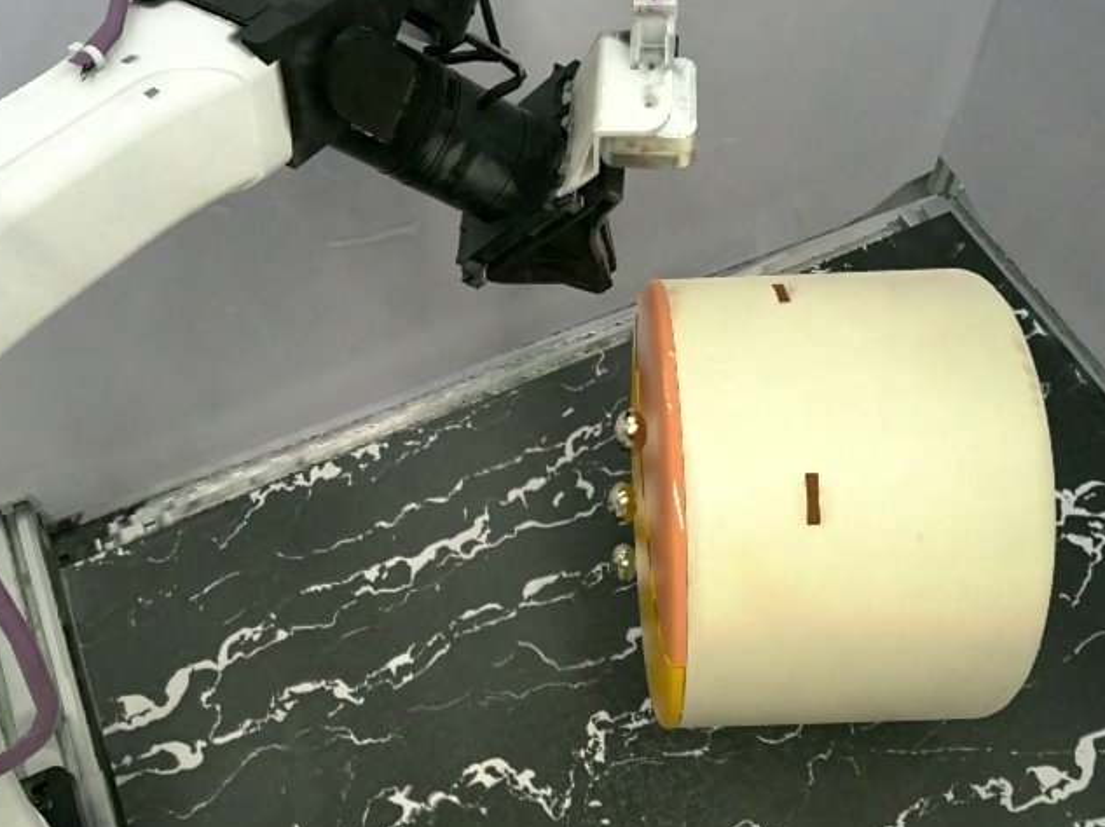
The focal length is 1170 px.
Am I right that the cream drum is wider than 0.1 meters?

Yes.

